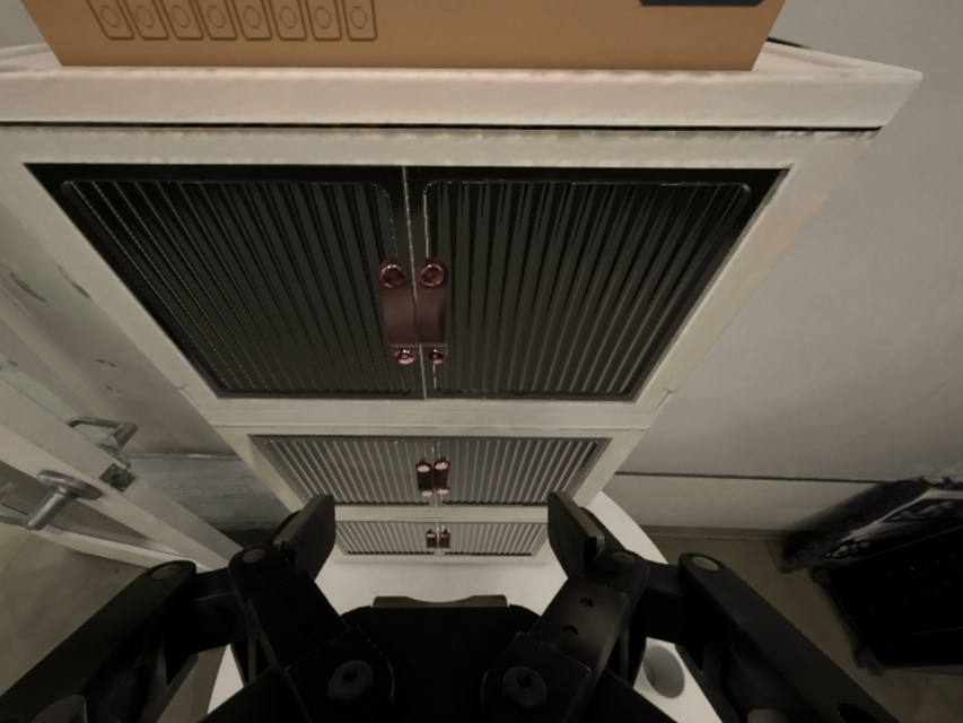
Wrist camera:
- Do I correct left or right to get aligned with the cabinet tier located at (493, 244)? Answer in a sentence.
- With respect to the fingers, the cabinet tier located at (493, 244) is located on the right.
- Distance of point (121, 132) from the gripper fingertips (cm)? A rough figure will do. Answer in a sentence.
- Point (121, 132) lies roughly 23 centimeters from the fingertips.
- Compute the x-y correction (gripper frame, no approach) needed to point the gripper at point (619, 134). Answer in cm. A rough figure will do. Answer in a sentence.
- To center point (619, 134) on the tool axis, the gripper moves 8 centimeters to the right and 17 centimeters up.
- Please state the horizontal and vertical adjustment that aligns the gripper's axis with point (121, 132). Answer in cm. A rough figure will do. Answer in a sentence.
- Aligning the claw with point (121, 132) in gripper coordinates takes 16 centimeters to the left and 17 centimeters up.
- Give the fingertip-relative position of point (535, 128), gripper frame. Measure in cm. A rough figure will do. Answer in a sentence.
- The displacement from the fingertips to point (535, 128) in the end-effector frame is 4 centimeters to the right, 17 centimeters up and 2 centimeters forward.
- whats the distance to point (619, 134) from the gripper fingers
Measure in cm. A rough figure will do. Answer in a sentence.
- The gap from the gripper tips to point (619, 134) is around 19 centimeters.
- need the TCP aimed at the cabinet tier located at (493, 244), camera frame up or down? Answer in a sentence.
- To point straight at the cabinet tier located at (493, 244), the robot's hand shifts in its camera picture up.
